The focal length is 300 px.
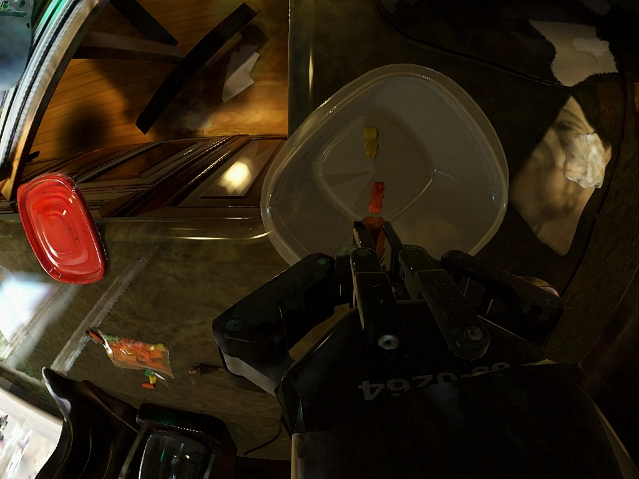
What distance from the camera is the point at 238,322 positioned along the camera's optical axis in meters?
0.086

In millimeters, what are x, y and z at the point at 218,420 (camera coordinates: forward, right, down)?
(485, -198, 355)

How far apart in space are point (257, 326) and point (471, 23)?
199mm

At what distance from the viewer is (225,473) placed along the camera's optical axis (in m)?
0.464

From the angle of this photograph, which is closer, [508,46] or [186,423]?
[508,46]

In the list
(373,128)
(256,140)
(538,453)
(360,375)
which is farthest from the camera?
(256,140)

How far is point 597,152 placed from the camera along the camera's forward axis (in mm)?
212

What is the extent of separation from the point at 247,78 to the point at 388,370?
117.0 cm

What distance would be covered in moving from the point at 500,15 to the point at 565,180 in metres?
0.252

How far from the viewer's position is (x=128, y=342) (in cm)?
36.0

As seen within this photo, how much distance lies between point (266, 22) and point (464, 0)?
3.548ft

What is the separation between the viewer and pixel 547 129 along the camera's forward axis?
0.235 m

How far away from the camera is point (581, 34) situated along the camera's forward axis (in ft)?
0.273

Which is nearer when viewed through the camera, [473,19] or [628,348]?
[473,19]

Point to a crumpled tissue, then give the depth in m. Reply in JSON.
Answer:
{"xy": [588, 162], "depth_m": 0.225}

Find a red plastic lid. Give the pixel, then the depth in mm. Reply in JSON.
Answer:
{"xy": [47, 223], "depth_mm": 274}

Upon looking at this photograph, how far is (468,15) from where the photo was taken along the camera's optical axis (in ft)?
0.404

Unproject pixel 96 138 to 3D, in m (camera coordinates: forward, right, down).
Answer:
(1.071, -1.058, -0.481)

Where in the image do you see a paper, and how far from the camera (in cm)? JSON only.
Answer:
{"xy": [234, 82], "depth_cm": 100.4}

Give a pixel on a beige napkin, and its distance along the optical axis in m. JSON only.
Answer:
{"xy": [536, 176], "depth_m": 0.260}

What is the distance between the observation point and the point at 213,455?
406 mm
